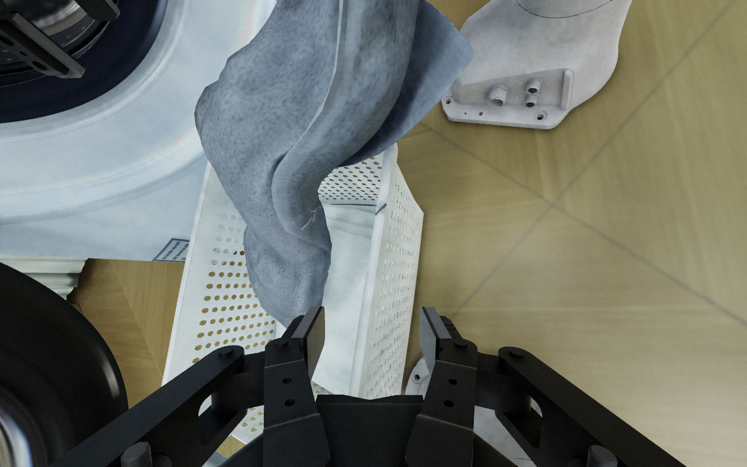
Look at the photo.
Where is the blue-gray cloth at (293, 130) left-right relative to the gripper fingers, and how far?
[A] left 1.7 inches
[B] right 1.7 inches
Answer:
A
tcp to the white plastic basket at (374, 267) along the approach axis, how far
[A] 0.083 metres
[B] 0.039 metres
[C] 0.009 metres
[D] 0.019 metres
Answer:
A
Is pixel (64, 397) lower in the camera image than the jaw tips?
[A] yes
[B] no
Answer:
A
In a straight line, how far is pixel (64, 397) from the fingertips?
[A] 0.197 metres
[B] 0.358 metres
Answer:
B
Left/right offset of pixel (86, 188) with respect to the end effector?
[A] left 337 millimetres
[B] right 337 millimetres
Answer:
A
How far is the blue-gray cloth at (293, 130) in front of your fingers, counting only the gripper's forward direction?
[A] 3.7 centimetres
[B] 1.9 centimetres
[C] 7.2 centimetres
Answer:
B
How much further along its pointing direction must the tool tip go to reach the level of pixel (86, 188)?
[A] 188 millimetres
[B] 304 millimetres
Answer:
A
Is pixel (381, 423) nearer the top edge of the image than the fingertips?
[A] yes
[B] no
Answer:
B
